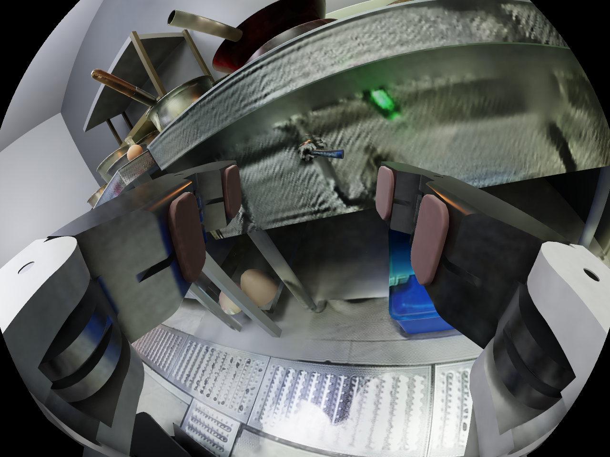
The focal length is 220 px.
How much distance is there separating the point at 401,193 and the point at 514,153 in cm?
32.7

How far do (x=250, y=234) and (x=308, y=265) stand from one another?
20.46 inches

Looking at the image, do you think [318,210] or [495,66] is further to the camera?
[318,210]

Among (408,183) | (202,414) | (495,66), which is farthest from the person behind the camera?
(202,414)

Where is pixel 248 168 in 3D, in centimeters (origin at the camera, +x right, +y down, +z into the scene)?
(-10.4, -11.0, 38.7)

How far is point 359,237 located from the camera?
108.1 centimetres

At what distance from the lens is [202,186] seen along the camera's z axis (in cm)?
10.4

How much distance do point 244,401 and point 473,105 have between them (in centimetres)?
101.9

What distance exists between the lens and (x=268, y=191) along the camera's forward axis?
16.14 inches

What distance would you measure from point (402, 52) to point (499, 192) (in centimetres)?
111.4

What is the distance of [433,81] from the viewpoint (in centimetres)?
21.4

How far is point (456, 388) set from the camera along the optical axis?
0.396 meters

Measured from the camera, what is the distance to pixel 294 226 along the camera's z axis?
3.727 feet

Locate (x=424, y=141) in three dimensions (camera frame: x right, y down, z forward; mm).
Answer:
(175, -128, 275)

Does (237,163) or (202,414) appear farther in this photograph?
(202,414)

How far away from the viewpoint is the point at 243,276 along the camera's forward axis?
2.577ft

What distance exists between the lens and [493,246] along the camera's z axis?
40mm

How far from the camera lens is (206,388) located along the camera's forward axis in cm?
70.5

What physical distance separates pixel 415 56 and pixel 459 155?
16.1 cm

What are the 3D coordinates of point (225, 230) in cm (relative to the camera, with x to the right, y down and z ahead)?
(-19.6, 0.5, 52.1)

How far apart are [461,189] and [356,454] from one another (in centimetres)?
70.9

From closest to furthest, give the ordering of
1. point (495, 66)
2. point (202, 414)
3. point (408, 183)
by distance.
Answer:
point (408, 183), point (495, 66), point (202, 414)
